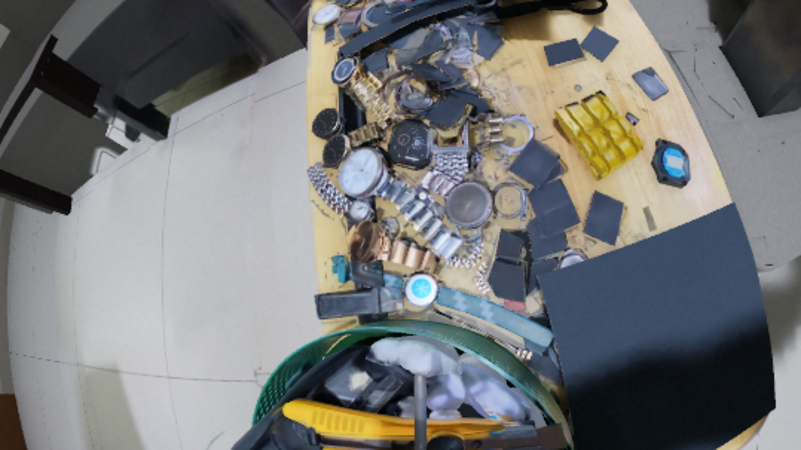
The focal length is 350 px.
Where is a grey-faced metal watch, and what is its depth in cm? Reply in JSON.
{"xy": [471, 198], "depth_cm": 29.3}
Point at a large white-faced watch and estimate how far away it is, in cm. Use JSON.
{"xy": [357, 183], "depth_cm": 30.7}
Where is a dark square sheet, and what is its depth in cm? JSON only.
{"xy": [538, 153], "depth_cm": 29.6}
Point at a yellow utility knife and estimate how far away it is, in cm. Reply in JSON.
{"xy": [393, 437], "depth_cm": 19.6}
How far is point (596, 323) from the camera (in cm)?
24.1
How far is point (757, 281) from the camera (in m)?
0.22
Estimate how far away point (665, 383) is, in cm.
22.1
